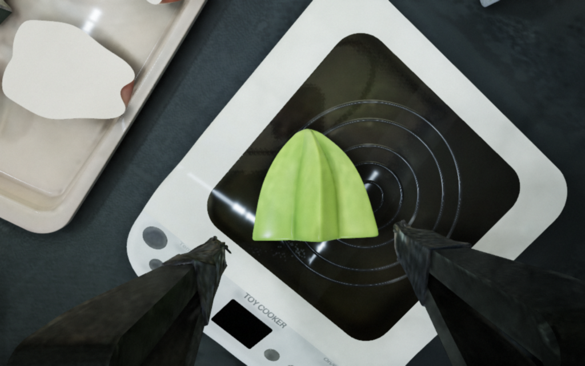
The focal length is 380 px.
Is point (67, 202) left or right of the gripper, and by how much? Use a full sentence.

The off-center distance of point (67, 202) from the gripper centerline is 12.4 cm to the left.

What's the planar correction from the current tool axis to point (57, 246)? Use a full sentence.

It's 14.1 cm to the left and 4.6 cm down in the gripper's frame.

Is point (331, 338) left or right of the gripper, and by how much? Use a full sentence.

The off-center distance of point (331, 338) from the gripper centerline is 1.3 cm to the right.

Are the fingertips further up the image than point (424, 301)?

Yes.

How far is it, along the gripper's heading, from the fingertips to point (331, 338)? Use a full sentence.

In the pointing direction, the distance still to close between the jaws and point (331, 338) is 1.1 cm.

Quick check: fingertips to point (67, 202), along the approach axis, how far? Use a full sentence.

The approach depth from the fingertips to point (67, 202) is about 5.3 cm.

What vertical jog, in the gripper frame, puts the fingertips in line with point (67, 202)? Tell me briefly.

It's 1.4 cm down.

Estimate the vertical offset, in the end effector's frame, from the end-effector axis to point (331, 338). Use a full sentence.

Aligning the fingers with point (331, 338), as seen in the wrist camera, takes a vertical move of 7.1 cm down.

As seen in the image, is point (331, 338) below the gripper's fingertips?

Yes.

